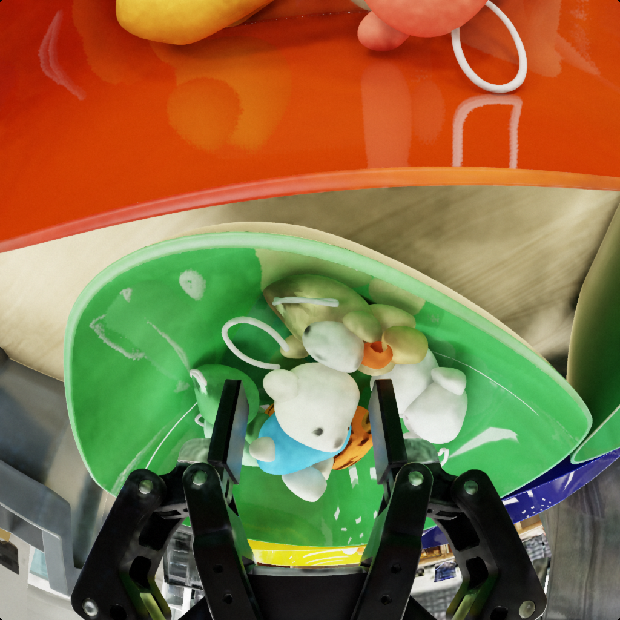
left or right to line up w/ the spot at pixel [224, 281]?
I'm going with left.

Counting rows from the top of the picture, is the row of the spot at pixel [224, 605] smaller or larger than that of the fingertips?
The row number is larger for the spot at pixel [224, 605].

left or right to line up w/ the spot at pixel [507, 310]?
I'm going with right.

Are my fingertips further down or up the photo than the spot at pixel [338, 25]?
The fingertips are further down in the photo.

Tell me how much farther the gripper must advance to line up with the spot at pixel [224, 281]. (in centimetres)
I'd say 1.1 cm.

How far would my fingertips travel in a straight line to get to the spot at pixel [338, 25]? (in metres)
Roughly 0.136 m.

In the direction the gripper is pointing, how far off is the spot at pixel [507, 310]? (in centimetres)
The spot at pixel [507, 310] is 3.8 cm ahead.

